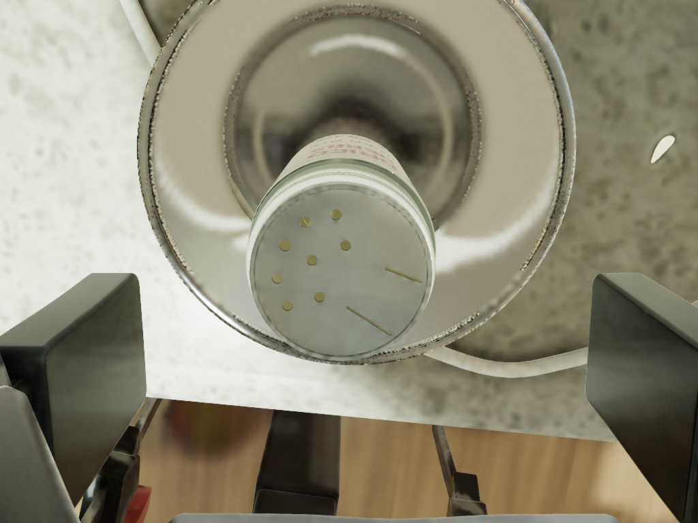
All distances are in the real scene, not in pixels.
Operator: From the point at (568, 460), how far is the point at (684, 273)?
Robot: 111.3 centimeters
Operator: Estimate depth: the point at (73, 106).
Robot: 25.4 centimeters
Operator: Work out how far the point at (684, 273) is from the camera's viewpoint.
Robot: 26.8 centimeters
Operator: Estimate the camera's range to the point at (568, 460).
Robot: 129.3 centimeters
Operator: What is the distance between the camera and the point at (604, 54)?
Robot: 25.0 centimeters
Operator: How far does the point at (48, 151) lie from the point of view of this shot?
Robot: 25.8 centimeters
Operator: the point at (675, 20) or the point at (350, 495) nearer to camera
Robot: the point at (675, 20)
